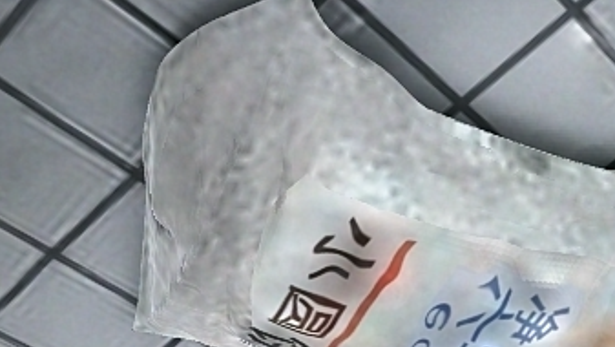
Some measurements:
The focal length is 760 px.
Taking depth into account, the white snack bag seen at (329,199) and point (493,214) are 4.2 cm apart.
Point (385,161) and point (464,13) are 4.3 cm apart.
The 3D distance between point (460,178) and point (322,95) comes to 4.1 cm.
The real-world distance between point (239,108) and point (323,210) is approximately 3.1 cm.
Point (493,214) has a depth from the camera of 18.7 cm.
